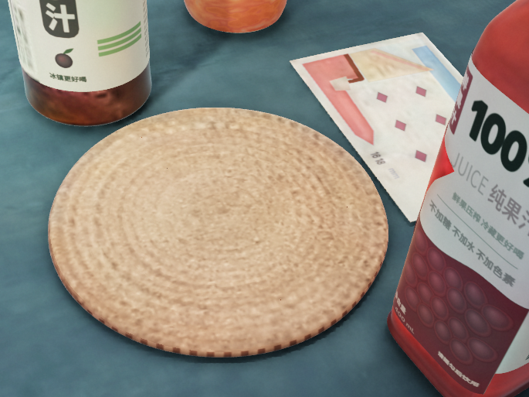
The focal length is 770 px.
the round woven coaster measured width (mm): 154
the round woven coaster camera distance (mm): 349
